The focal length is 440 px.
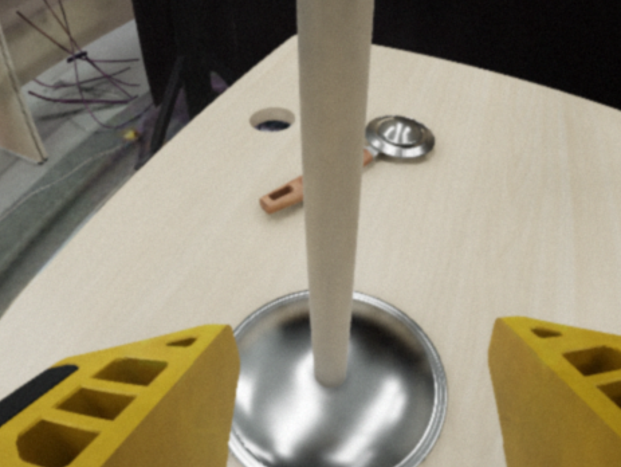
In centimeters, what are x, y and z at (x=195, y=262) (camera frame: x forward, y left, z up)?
(33.2, 9.0, -2.3)

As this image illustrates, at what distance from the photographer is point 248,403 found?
246 mm

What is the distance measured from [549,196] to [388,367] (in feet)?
0.822

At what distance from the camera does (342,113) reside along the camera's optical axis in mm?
109

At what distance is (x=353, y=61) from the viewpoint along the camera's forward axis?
0.099 m

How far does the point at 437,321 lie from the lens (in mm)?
293

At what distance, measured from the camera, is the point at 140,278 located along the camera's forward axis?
12.64 inches

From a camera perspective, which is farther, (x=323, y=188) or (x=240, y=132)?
(x=240, y=132)

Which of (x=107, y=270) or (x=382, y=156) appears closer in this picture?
(x=107, y=270)

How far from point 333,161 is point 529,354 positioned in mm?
74

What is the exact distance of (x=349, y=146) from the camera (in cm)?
11.8

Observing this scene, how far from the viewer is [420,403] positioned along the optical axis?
245 millimetres

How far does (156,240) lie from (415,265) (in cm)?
21.0

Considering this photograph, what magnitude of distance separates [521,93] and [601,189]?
19.8 centimetres

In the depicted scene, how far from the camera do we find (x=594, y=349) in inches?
2.54

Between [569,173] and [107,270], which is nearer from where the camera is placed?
[107,270]

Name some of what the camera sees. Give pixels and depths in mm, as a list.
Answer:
- wooden handled utensil (407, 126): 413 mm

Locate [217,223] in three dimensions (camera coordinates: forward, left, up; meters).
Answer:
(0.360, 0.078, 0.008)
